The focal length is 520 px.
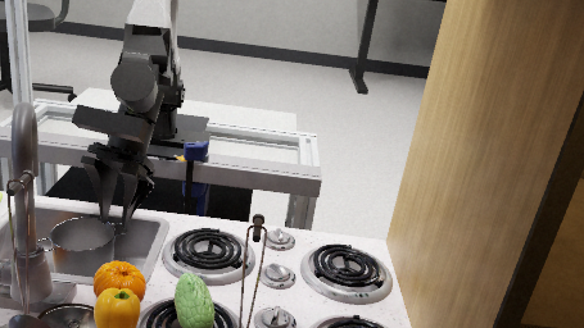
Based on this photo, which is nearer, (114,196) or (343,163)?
(114,196)

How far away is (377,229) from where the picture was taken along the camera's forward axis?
1.969m

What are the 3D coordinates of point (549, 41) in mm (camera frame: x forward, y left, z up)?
(434, -205, 98)

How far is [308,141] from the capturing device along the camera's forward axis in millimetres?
1199

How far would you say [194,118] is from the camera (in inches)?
47.12

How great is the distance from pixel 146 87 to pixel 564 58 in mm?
472

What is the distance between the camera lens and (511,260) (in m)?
0.448

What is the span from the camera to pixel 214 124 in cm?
119.1

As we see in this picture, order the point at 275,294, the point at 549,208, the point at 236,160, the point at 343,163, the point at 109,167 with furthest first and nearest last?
the point at 343,163 → the point at 236,160 → the point at 109,167 → the point at 275,294 → the point at 549,208

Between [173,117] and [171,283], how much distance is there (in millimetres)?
433

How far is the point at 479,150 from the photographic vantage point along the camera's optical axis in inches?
21.34

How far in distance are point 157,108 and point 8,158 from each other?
454 mm

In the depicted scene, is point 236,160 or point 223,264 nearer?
point 223,264

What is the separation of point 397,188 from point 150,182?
170.3 centimetres

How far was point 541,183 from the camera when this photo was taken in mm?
419

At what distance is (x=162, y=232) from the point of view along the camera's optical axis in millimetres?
781

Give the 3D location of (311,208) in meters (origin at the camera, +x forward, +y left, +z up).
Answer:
(1.049, -0.037, -0.088)
